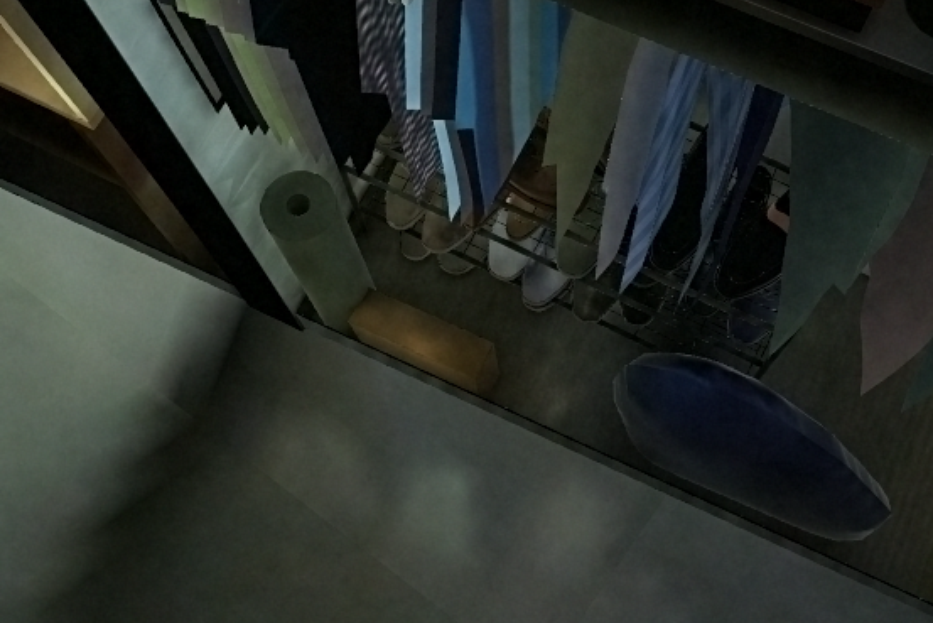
### how long is the carton at x=419, y=335
0.33 metres.

### What's the depth to the carton at x=419, y=335?
2.33 metres.

